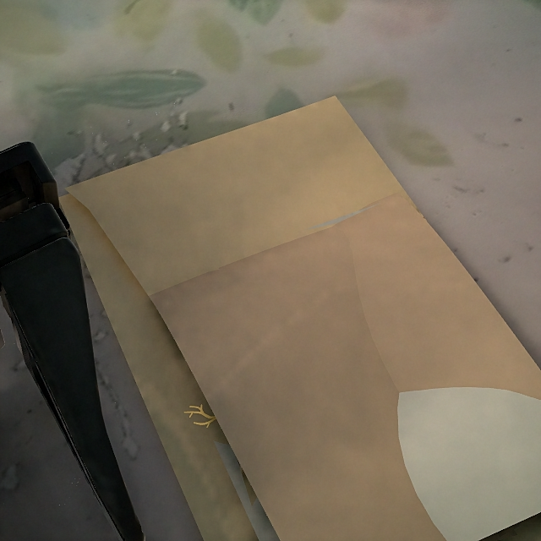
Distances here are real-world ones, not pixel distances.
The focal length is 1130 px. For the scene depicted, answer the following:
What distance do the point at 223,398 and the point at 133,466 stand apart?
34mm

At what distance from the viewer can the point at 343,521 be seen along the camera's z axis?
0.30 metres

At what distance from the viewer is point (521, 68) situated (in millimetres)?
432

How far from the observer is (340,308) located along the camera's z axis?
0.35 m

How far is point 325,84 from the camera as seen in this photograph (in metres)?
0.44

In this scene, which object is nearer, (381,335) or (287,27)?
(381,335)

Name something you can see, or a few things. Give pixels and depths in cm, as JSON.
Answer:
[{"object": "tan envelope", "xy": [176, 201], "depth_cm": 39.6}]

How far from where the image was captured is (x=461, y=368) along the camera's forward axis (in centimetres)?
33.5

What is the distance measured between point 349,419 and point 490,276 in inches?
3.00

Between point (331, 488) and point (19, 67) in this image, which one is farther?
point (19, 67)

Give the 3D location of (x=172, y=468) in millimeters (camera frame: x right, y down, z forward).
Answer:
(-29, 59, 332)

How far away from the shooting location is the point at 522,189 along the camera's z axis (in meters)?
0.39

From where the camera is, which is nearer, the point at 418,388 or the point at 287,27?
the point at 418,388

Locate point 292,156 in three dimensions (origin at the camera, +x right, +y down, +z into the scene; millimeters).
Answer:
(8, -41, 407)

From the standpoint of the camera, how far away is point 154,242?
0.38 m

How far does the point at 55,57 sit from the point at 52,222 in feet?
0.67

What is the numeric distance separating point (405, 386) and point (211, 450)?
0.198 ft

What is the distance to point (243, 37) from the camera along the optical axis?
1.511 feet
